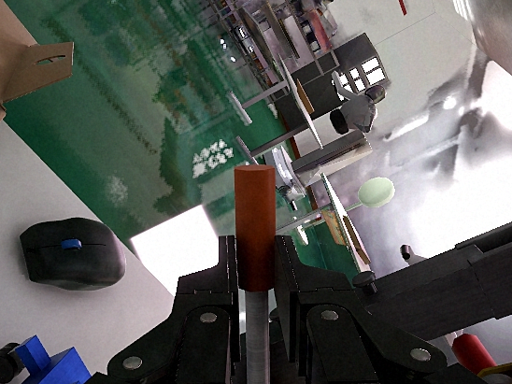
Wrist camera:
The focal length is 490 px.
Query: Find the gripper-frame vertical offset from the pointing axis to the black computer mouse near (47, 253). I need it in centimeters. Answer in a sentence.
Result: Move the gripper 8.4 centimetres down.
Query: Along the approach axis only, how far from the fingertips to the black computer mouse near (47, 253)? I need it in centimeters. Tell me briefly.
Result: Roughly 17.0 centimetres ahead of the tips.
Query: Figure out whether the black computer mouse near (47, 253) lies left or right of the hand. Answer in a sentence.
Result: The answer is left.
